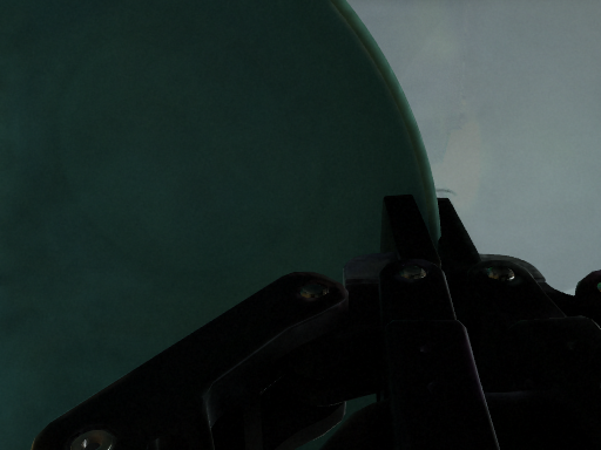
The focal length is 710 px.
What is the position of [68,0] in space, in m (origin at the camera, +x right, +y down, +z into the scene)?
(-0.068, -0.066, 0.207)

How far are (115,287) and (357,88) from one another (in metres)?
0.114

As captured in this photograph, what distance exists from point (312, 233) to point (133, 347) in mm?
75

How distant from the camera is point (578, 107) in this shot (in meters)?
1.192

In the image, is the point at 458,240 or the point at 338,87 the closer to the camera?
the point at 458,240

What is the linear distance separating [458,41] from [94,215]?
1042 mm

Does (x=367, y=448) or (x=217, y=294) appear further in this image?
(x=217, y=294)

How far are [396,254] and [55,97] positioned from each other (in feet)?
0.439

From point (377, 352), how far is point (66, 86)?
0.145 meters

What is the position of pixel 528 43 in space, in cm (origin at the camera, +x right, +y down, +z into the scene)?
(38.9, -30.9, 120.8)

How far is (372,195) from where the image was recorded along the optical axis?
204mm

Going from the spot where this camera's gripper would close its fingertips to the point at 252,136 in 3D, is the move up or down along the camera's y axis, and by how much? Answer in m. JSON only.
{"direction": "up", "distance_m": 0.029}

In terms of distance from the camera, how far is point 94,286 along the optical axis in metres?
0.246

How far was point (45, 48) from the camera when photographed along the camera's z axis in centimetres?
21.7

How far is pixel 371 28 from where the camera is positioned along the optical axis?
1152 millimetres

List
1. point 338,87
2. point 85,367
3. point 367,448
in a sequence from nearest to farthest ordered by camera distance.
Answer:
point 367,448
point 338,87
point 85,367

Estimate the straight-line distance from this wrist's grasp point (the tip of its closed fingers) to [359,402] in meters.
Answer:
0.047

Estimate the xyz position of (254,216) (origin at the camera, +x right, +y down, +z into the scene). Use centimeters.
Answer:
(-1.5, -0.3, 22.8)

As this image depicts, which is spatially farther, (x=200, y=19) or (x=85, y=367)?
(x=85, y=367)

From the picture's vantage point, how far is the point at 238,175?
22.3 centimetres

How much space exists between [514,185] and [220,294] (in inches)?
37.81

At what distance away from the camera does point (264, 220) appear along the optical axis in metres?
0.228

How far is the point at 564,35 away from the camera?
1228 millimetres

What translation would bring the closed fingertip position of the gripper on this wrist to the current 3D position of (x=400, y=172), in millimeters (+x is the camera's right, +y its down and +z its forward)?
(-2, -15, 7)

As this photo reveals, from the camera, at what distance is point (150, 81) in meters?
0.217

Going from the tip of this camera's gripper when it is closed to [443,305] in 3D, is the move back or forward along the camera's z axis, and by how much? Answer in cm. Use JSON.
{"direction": "back", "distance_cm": 5.7}

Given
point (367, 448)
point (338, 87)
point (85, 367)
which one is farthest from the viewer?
point (85, 367)
